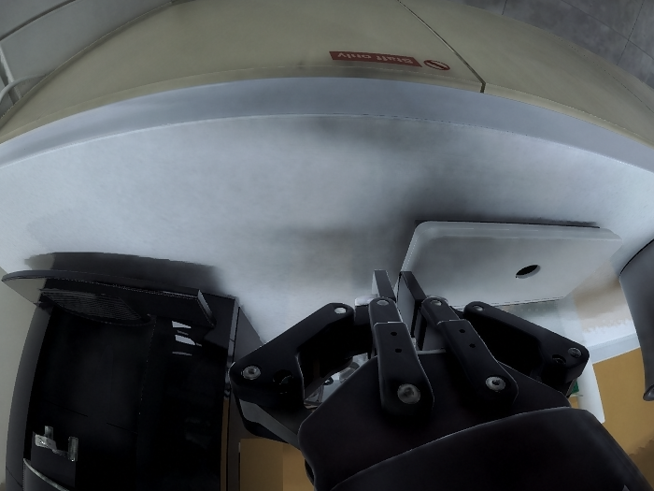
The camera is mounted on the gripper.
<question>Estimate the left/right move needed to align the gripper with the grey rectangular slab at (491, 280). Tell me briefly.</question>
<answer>For the grey rectangular slab at (491, 280): 7.9 cm right.</answer>
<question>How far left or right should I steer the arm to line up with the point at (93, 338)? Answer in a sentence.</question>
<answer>It comes to 29.0 cm left.</answer>
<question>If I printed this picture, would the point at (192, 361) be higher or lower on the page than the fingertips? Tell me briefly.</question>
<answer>The point at (192, 361) is lower in the picture.</answer>
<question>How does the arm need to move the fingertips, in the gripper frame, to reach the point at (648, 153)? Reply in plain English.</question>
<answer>23.3 cm right, 10.2 cm up and 1.0 cm forward to reach the point at (648, 153).</answer>
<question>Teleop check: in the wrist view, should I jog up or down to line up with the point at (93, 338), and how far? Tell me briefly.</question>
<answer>About 8.5 cm down.</answer>
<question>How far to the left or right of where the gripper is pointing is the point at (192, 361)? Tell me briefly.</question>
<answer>Estimate: 14.9 cm left.</answer>
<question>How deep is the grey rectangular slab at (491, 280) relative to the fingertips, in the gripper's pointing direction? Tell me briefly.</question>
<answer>Estimated 2.2 cm.</answer>
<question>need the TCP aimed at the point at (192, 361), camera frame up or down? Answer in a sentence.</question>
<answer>Move the hand down.</answer>
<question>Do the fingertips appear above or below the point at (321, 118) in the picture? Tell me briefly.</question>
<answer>The fingertips appear below the point at (321, 118) in the picture.</answer>
